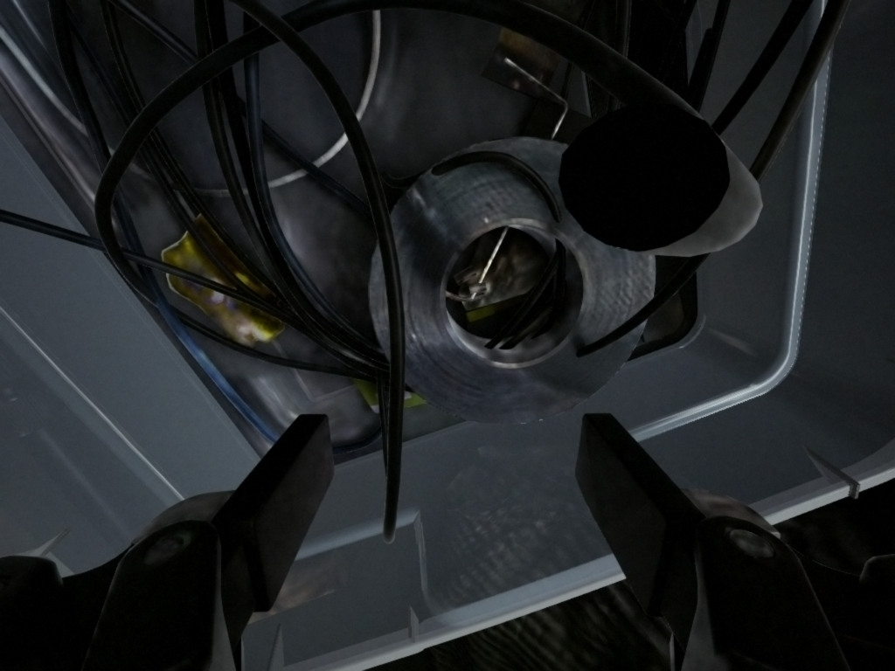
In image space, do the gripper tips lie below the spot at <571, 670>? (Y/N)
N
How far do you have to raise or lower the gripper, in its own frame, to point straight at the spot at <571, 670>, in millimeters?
204 down
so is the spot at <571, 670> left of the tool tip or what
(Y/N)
N
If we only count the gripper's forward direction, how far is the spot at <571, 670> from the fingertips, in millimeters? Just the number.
58
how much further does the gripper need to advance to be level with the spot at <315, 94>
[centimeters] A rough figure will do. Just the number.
13
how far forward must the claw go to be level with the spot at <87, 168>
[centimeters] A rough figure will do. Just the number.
12
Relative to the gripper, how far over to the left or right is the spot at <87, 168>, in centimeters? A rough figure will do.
20 to the left
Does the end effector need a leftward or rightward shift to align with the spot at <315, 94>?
left
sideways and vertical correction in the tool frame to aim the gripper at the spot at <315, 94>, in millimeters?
75 to the left, 129 up
